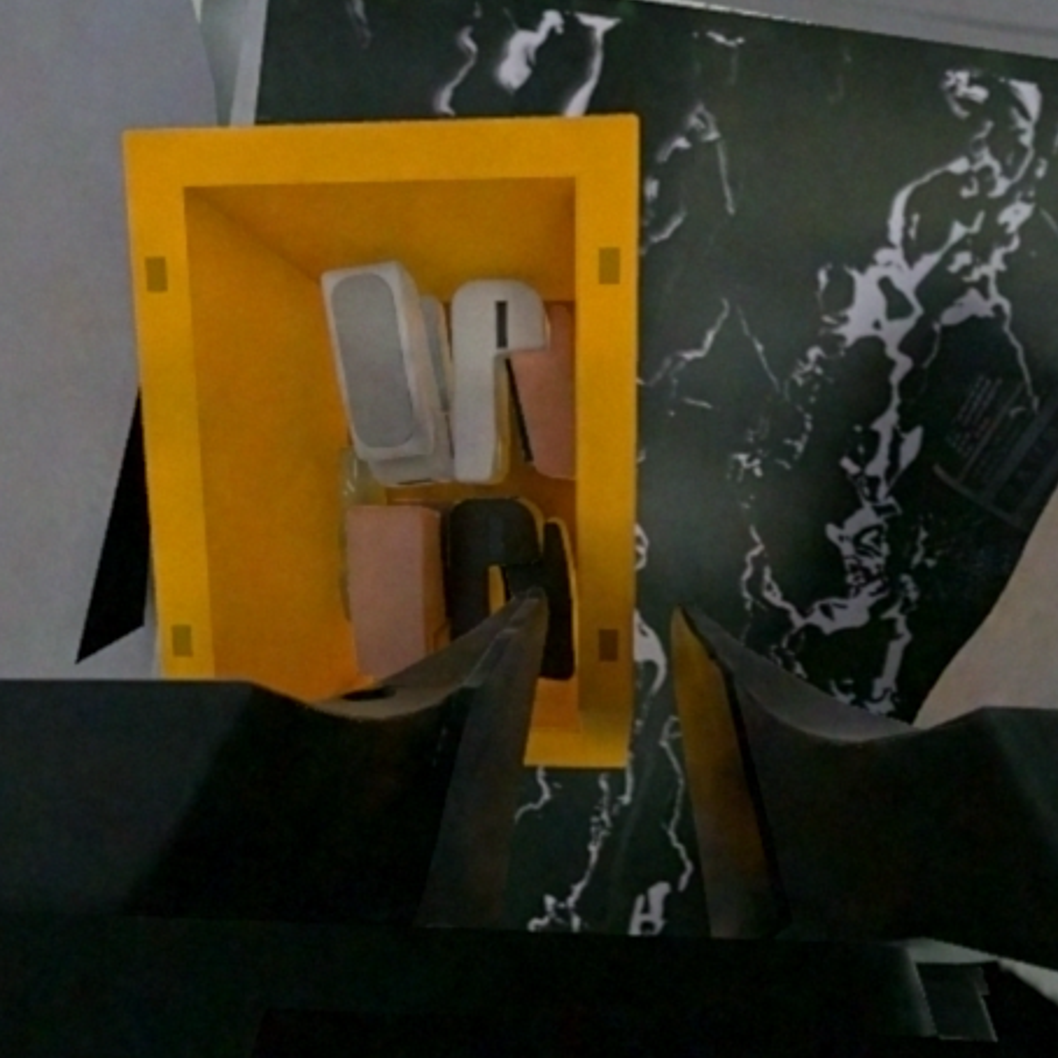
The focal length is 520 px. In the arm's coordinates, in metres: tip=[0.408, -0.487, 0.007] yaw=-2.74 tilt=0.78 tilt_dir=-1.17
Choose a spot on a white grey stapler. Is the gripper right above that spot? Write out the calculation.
White grey stapler: pixel (404, 369)
Spot straight below the gripper: (608, 562)
Error right in the image ≈ -0.061 m
Error up in the image ≈ 0.064 m
Image right, in the arm's axes = (cos(yaw), sin(yaw)) = (cos(-2.74), sin(-2.74)) = (-0.920, -0.391)
Image up, in the arm's axes = (-sin(yaw), cos(yaw)) = (0.391, -0.920)
Move = error right × image right + error up × image up = -0.061 × (-0.920, -0.391) + 0.064 × (0.391, -0.920) = (0.081, -0.035) m
New position = tip + move = (0.408, -0.487) + (0.081, -0.035) = (0.489, -0.522) m
Length of the move = √(0.081² + (-0.035)²) = 0.088 m
Lined up (within 0.02 m)? 0.088 ≥ 0.02, so no
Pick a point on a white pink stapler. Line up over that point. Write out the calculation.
White pink stapler: pixel (518, 332)
Spot straight below the gripper: (608, 562)
Error right in the image ≈ -0.030 m
Error up in the image ≈ 0.080 m
Image right, in the arm's axes = (cos(yaw), sin(yaw)) = (cos(-2.74), sin(-2.74)) = (-0.920, -0.391)
Image up, in the arm's axes = (-sin(yaw), cos(yaw)) = (0.391, -0.920)
Move = error right × image right + error up × image up = -0.030 × (-0.920, -0.391) + 0.080 × (0.391, -0.920) = (0.059, -0.062) m
New position = tip + move = (0.408, -0.487) + (0.059, -0.062) = (0.467, -0.549) m
Length of the move = √(0.059² + (-0.062)²) = 0.086 m
Lined up before moving (within 0.02 m)? 0.086 ≥ 0.02, so no
